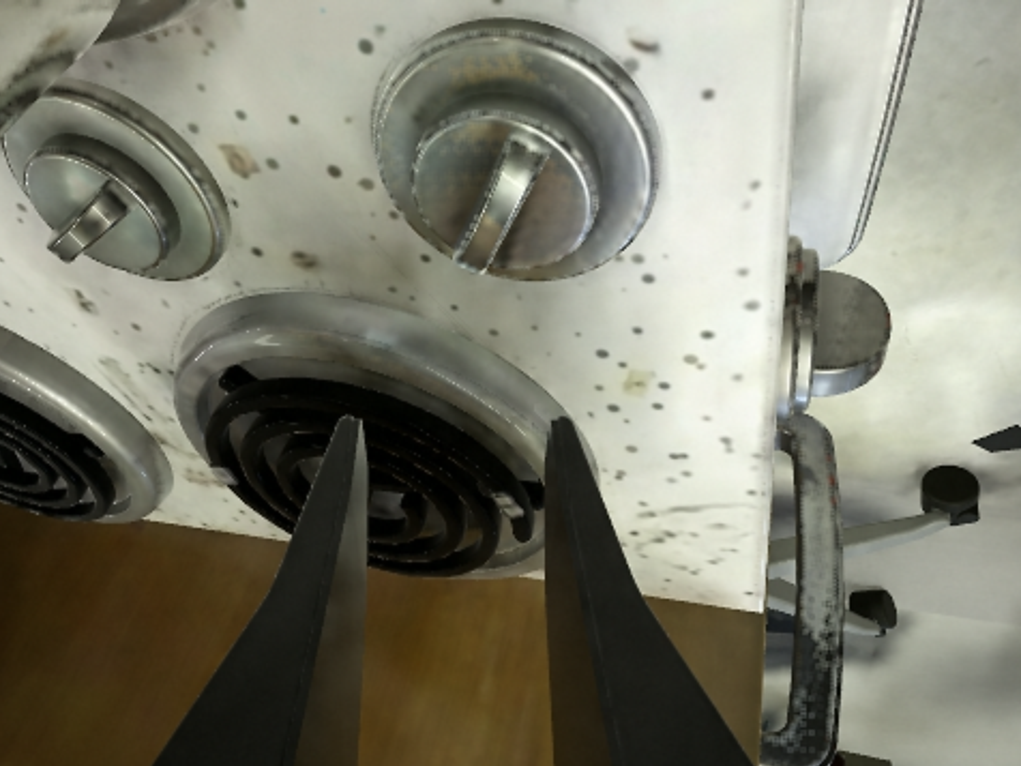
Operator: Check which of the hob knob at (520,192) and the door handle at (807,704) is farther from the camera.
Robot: The door handle.
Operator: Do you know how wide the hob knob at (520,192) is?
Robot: Around 33 mm.
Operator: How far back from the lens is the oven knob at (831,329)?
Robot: Around 213 mm.
